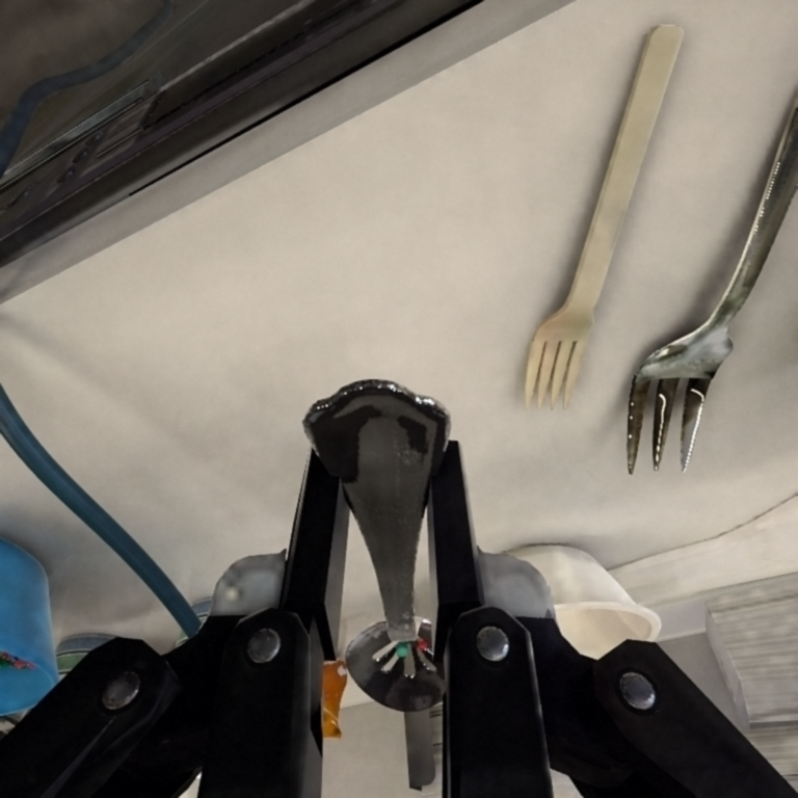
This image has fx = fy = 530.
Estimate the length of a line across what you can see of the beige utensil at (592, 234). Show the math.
Physical size ≈ 14.8 cm
Edges: (538, 410), (658, 25)
Size in the image = sqrt((658 - 538)^2 + (410 - 25)^2) = 403 px
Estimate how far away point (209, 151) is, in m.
0.211
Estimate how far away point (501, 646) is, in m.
0.074
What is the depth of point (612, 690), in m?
0.071
